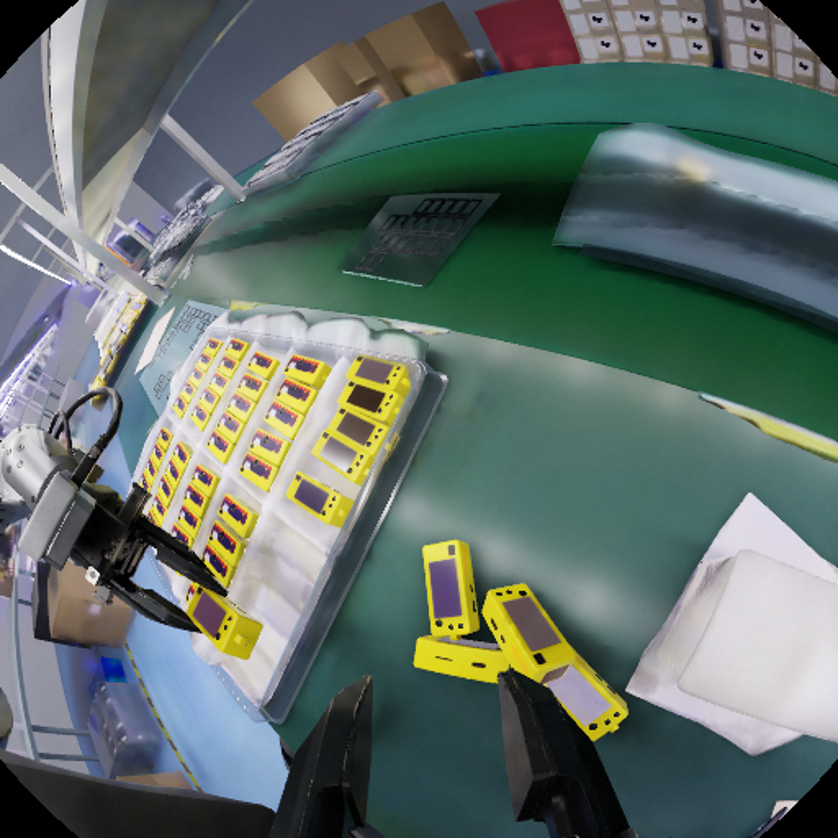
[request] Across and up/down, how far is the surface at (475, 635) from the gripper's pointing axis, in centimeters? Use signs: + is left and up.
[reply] [-3.0, -6.1]
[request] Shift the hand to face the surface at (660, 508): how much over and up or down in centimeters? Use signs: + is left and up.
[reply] [-14.1, 2.6]
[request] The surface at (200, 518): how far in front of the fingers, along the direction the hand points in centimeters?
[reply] 25.6
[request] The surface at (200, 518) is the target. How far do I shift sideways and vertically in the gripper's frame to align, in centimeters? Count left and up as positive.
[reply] [25.4, -4.4]
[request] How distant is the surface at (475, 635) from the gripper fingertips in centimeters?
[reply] 12.4
